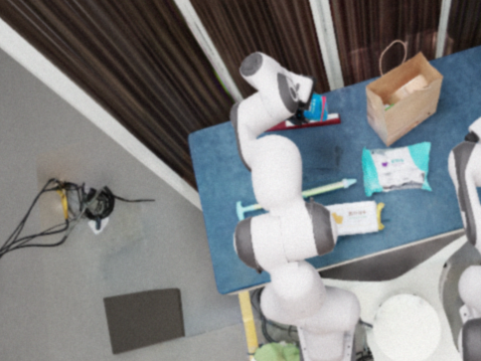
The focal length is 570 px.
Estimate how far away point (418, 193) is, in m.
1.87
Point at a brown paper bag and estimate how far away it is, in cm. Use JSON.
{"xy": [398, 114], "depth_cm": 178.9}
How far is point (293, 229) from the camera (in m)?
1.15
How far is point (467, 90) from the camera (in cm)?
196.7
